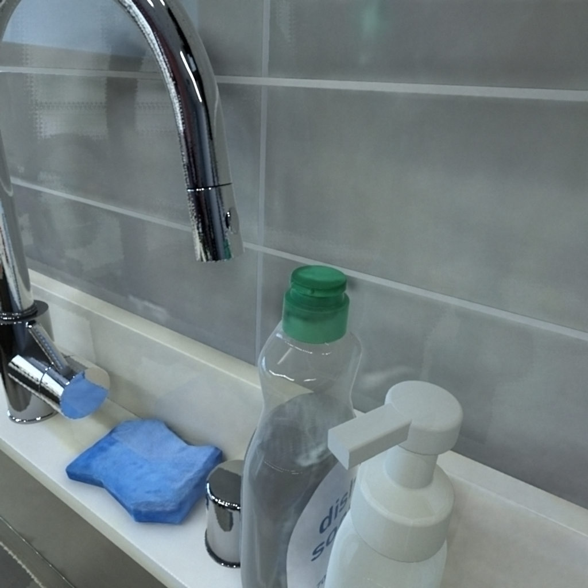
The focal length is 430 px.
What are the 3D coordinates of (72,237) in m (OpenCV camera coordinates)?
(-0.216, -0.055, 0.418)

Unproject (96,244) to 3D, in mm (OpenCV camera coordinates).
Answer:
(-184, -46, 400)

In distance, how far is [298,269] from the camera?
8.10 inches

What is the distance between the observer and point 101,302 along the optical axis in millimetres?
423

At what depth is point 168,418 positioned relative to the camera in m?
0.397

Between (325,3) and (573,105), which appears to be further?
(325,3)

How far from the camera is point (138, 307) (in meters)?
0.397

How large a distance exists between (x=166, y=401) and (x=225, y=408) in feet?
0.246

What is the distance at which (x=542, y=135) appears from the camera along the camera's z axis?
0.620 ft

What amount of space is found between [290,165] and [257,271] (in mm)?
79

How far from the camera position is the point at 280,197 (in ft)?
0.897

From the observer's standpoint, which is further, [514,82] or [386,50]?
[386,50]

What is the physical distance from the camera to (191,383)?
0.359 m

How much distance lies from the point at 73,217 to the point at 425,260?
0.333 m

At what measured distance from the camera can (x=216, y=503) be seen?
10.93 inches

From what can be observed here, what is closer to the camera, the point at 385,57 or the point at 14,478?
the point at 385,57

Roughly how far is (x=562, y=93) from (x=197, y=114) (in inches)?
6.55
